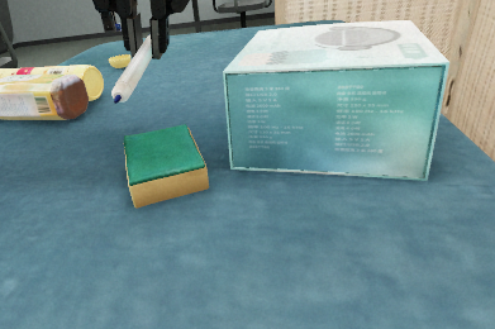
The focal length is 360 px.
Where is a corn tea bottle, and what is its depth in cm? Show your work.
Location: (25, 94)
Edges: (30, 74), (30, 120)
Size in the image = 120 - 74 = 46 px
True size ~ 6.5 cm
Depth = focal length * true size / size in the image = 360 * 6.5 / 46 = 50.9 cm
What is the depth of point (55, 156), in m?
0.407
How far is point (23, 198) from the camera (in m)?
0.335
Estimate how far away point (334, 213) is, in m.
0.259
